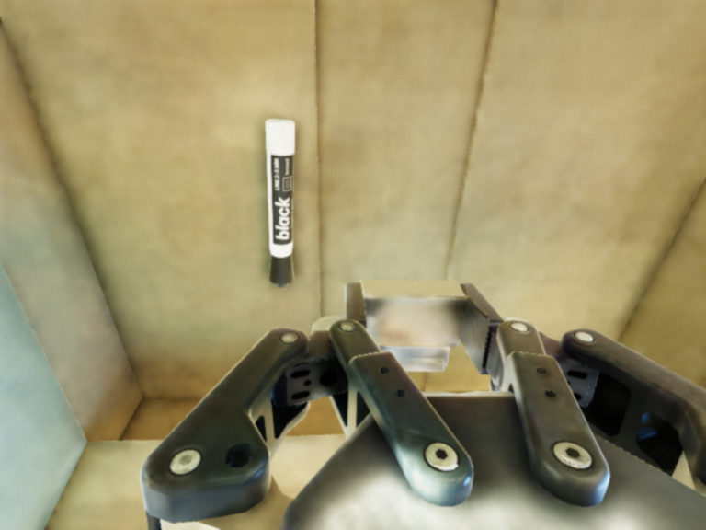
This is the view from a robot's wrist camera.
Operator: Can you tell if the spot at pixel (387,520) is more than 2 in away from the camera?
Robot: Yes
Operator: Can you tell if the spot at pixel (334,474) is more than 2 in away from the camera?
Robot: Yes
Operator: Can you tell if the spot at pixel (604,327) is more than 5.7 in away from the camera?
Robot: Yes
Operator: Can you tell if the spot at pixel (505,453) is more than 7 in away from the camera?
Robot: No
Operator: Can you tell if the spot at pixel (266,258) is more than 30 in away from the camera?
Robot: No
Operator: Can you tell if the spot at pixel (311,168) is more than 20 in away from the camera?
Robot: No
